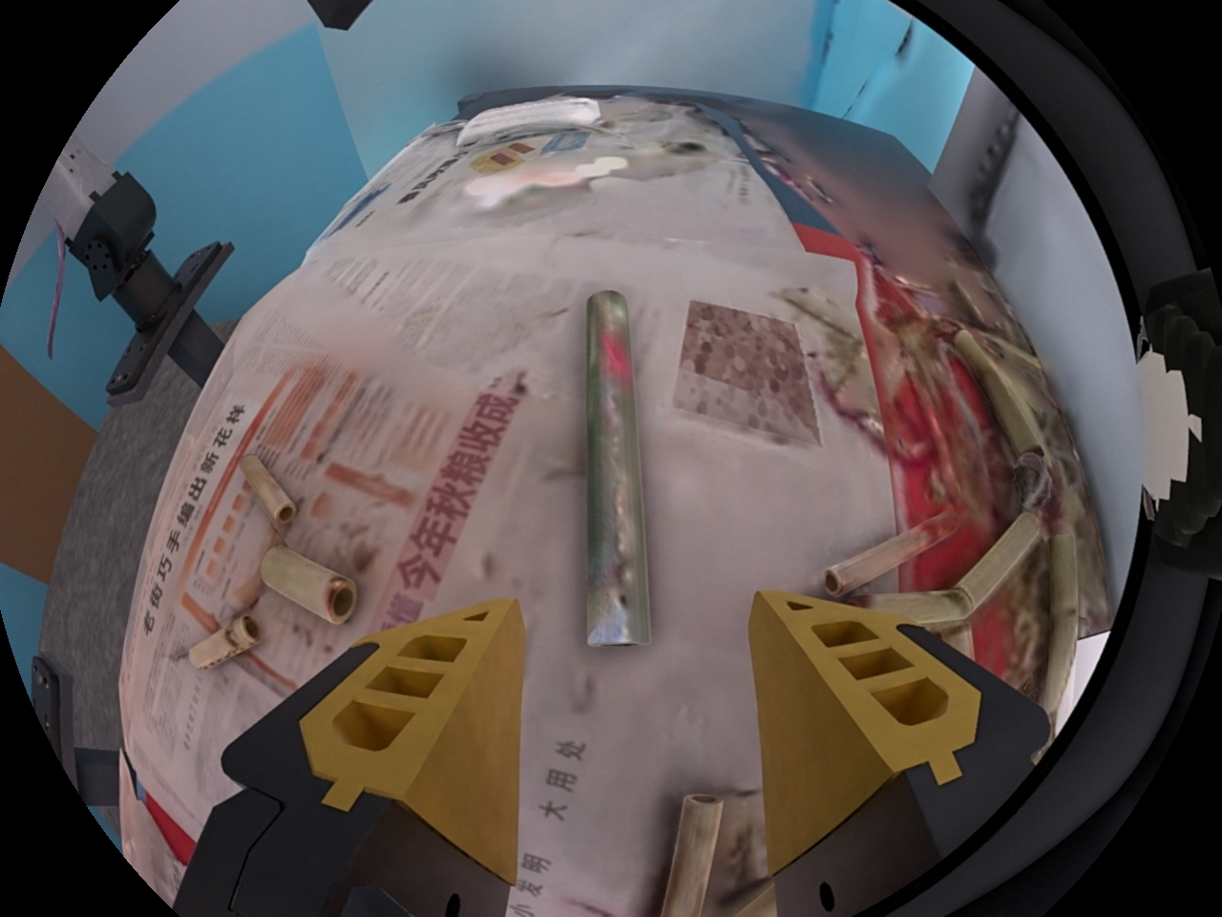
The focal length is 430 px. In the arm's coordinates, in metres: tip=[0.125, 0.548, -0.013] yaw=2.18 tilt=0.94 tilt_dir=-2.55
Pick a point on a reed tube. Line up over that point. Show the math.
Reed tube: pixel (337, 598)
Going straight down, the gripper lands at: (631, 627)
Gap right in the picture ≈ -0.123 m
Gap up in the picture ≈ 0.007 m
Picture right, in the arm's axes = (cos(yaw), sin(yaw)) = (cos(2.18), sin(2.18)) = (-0.572, 0.820)
Picture up, in the arm's axes = (-sin(yaw), cos(yaw)) = (-0.820, -0.572)
Move = gap right * picture right + gap up * picture up = -0.123 * (-0.572, 0.820) + 0.007 * (-0.820, -0.572) = (0.065, -0.105) m
New position = tip + move = (0.125, 0.548) + (0.065, -0.105) = (0.190, 0.443) m
Distance to move = sqrt(0.065^2 + (-0.105)^2) = 0.123 m
Lined up before the move (within 0.02 m)? 0.123 >= 0.02, so no
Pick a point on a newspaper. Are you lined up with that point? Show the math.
Newspaper: pixel (644, 180)
Going straight down, the gripper lands at: (631, 627)
Gap right in the picture ≈ 0.025 m
Gap up in the picture ≈ 0.329 m
Picture right, in the arm's axes = (cos(yaw), sin(yaw)) = (cos(2.18), sin(2.18)) = (-0.572, 0.820)
Picture up, in the arm's axes = (-sin(yaw), cos(yaw)) = (-0.820, -0.572)
Move = gap right * picture right + gap up * picture up = 0.025 * (-0.572, 0.820) + 0.329 * (-0.820, -0.572) = (-0.284, -0.168) m
New position = tip + move = (0.125, 0.548) + (-0.284, -0.168) = (-0.159, 0.380) m
Distance to move = sqrt((-0.284)^2 + (-0.168)^2) = 0.330 m
Lined up (within 0.02 m)? 0.330 >= 0.02, so no
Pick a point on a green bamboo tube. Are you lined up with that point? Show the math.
Green bamboo tube: pixel (609, 399)
Going straight down, the gripper lands at: (631, 627)
Gap right in the picture ≈ -0.006 m
Gap up in the picture ≈ 0.089 m
Picture right, in the arm's axes = (cos(yaw), sin(yaw)) = (cos(2.18), sin(2.18)) = (-0.572, 0.820)
Picture up, in the arm's axes = (-sin(yaw), cos(yaw)) = (-0.820, -0.572)
Move = gap right * picture right + gap up * picture up = -0.006 * (-0.572, 0.820) + 0.089 * (-0.820, -0.572) = (-0.070, -0.056) m
New position = tip + move = (0.125, 0.548) + (-0.070, -0.056) = (0.055, 0.492) m
Distance to move = sqrt((-0.070)^2 + (-0.056)^2) = 0.090 m
Lined up (within 0.02 m)? 0.090 >= 0.02, so no
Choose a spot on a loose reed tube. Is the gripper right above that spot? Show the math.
Loose reed tube: pixel (267, 488)
Going straight down, the gripper lands at: (631, 627)
Gap right in the picture ≈ -0.175 m
Gap up in the picture ≈ 0.053 m
Picture right, in the arm's axes = (cos(yaw), sin(yaw)) = (cos(2.18), sin(2.18)) = (-0.572, 0.820)
Picture up, in the arm's axes = (-sin(yaw), cos(yaw)) = (-0.820, -0.572)
Move = gap right * picture right + gap up * picture up = -0.175 * (-0.572, 0.820) + 0.053 * (-0.820, -0.572) = (0.057, -0.174) m
New position = tip + move = (0.125, 0.548) + (0.057, -0.174) = (0.182, 0.374) m
Distance to move = sqrt(0.057^2 + (-0.174)^2) = 0.183 m
Lined up (within 0.02 m)? 0.183 >= 0.02, so no
